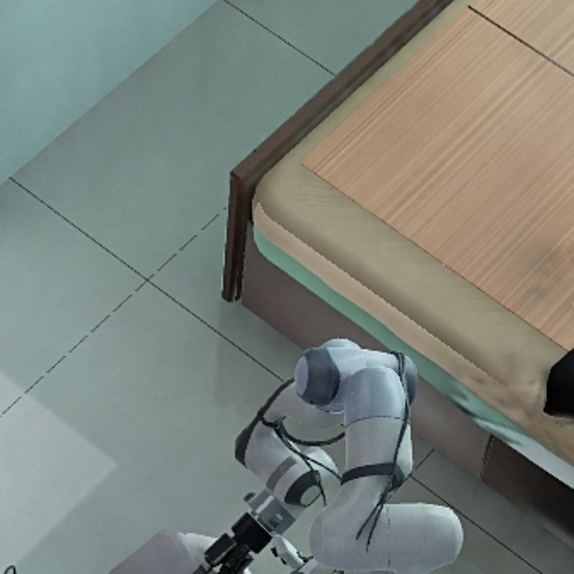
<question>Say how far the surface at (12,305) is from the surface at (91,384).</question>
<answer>0.29 m</answer>
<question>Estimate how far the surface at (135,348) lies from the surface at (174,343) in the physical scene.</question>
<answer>0.09 m</answer>
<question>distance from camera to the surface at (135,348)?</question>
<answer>4.85 m</answer>
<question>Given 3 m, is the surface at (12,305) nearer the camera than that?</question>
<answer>no</answer>
